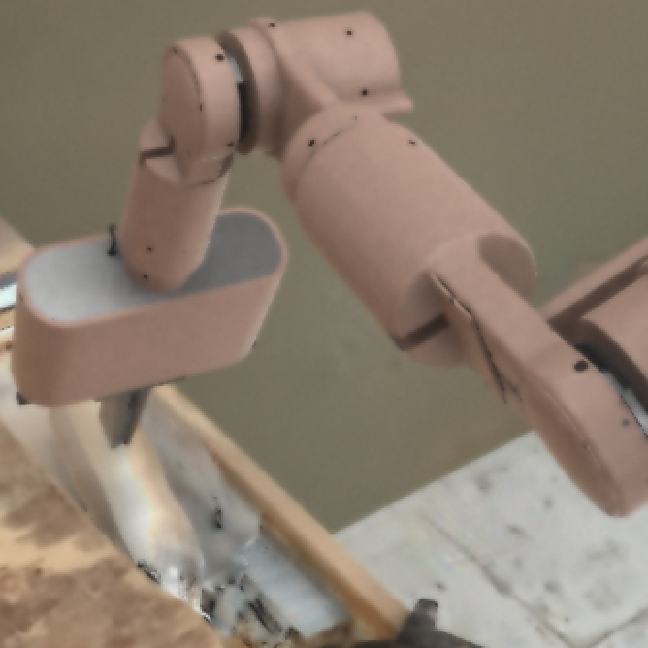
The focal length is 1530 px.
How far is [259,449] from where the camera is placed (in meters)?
1.906

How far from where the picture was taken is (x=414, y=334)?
609 mm

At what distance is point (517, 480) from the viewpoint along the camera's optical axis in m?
2.247

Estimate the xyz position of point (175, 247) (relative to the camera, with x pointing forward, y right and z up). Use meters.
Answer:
(0.788, -0.076, 0.039)

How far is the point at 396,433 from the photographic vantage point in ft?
6.860

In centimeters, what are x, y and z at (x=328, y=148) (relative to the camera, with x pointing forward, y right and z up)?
(64.3, 0.2, 7.4)

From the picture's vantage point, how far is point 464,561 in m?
2.111

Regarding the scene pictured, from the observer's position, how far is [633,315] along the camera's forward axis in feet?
1.727

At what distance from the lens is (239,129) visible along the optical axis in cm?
72.3

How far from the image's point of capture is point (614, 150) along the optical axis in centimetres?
204.6

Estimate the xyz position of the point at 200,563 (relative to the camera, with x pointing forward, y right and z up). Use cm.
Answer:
(95.4, -7.6, -14.9)

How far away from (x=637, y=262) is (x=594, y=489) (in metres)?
0.093

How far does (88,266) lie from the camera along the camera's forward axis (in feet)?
2.724
